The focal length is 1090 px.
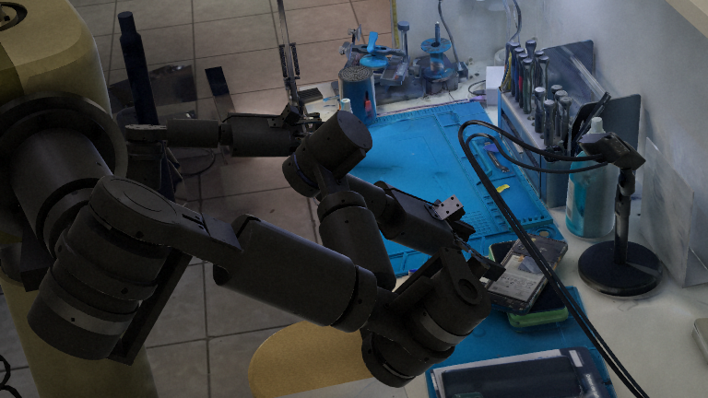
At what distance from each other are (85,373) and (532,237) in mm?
662

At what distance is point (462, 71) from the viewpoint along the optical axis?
6.793ft

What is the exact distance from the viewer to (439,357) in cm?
109.5

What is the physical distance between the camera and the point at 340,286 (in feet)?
3.390

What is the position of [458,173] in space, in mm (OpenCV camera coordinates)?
(174, -42, 1821)

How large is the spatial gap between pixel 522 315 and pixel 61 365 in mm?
614

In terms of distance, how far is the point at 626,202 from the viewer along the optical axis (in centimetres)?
149.8

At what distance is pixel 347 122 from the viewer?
127.4cm

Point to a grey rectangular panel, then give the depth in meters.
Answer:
[666, 239], 1.559 meters

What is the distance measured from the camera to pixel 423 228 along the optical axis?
4.571 ft

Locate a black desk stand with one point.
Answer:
[595,268]

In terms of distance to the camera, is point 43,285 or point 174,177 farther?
point 174,177

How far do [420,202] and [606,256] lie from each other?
309 mm

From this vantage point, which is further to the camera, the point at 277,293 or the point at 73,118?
the point at 73,118

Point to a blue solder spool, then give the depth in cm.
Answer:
(443, 75), 203.5 cm

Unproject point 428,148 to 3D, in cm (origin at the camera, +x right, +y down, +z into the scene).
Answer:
(12.9, -8.7, 189.4)

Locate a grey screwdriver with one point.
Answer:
(566, 104)

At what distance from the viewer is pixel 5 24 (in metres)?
1.211

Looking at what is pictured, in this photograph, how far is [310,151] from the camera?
1278 millimetres

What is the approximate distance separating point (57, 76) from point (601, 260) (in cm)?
82.6

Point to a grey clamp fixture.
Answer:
[400,61]
